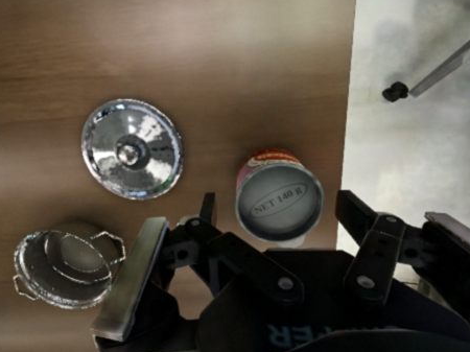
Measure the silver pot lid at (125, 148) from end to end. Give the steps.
True size ≈ 9.8 cm
Edges: (81, 148), (183, 148)
Size in the image = 183 − 81 = 102 px
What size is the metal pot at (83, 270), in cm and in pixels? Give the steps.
True size ≈ 9.9 cm
Edges: (15, 249), (113, 276)
Size in the image = √((113 − 15)² + (276 − 249)²) = 102 px
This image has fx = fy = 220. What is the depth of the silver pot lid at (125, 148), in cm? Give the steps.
Depth = focal length × true size / size in the image = 220 × 9.8 / 102 = 21.1 cm
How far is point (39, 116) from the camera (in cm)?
20.9
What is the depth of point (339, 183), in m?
0.217
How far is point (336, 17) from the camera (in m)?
0.174
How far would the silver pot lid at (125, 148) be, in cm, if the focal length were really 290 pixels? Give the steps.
Depth = focal length × true size / size in the image = 290 × 9.8 / 102 = 27.9 cm
